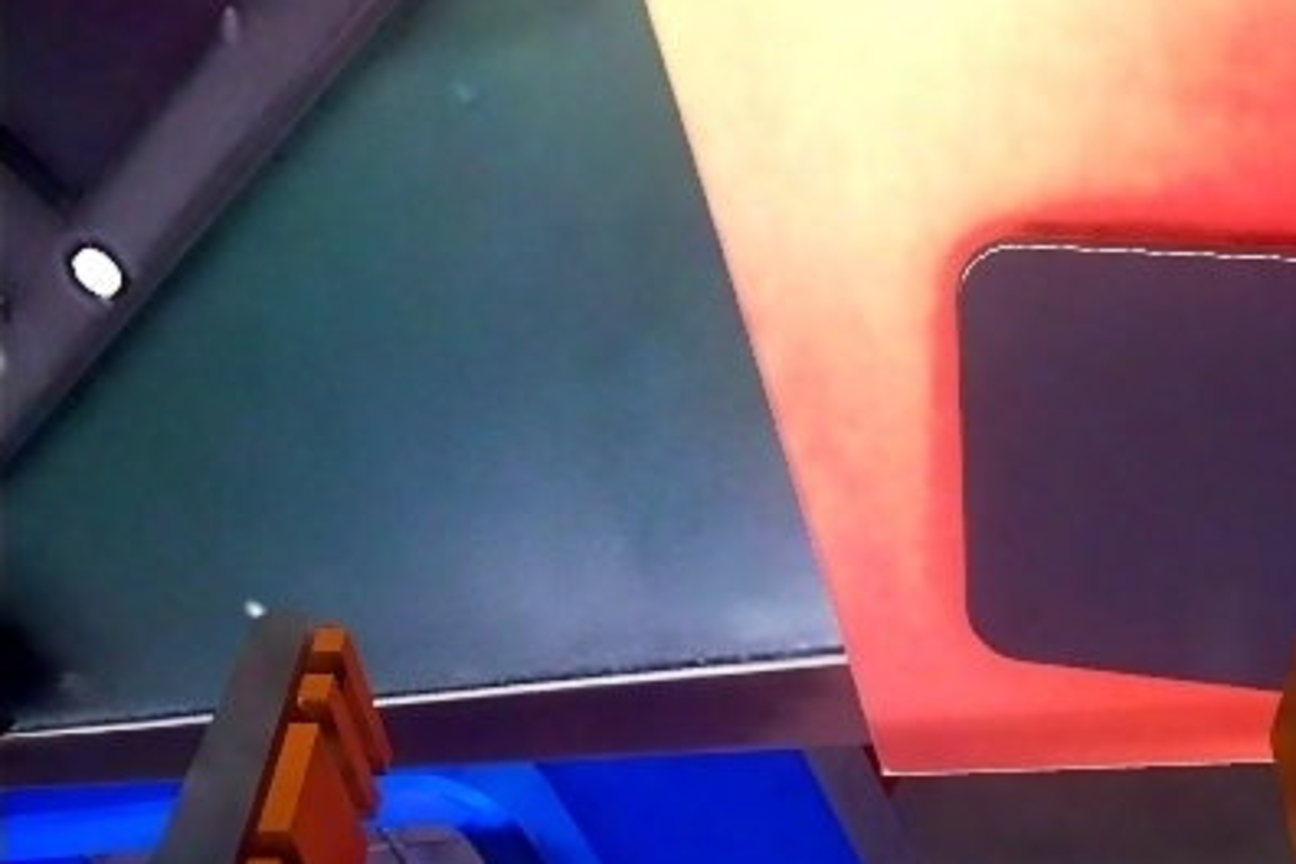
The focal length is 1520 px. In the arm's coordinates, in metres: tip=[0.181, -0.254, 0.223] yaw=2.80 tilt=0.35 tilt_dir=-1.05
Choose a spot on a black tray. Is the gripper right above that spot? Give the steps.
Black tray: at (283, 37)
Where the gripper would land: (1070, 106)
Offset right in the picture ~ -0.153 m
Offset up in the picture ~ -0.013 m (measured parallel to the ground, though from here the point appears above the landing spot)
Picture right, in the arm's axes = (cos(yaw), sin(yaw)) = (cos(2.80), sin(2.80)) = (-0.942, 0.335)
Picture up, in the arm's axes = (-sin(yaw), cos(yaw)) = (-0.335, -0.942)
Move = offset right * picture right + offset up * picture up = -0.153 * (-0.942, 0.335) + (-0.013) * (-0.335, -0.942) = (0.148, -0.039) m
Goal = tip + move = (0.181, -0.254) + (0.148, -0.039) = (0.329, -0.293) m
Distance to move = sqrt(0.148**2 + (-0.039)**2) = 0.153 m
Lined up (within 0.02 m)? 0.153 >= 0.02, so no
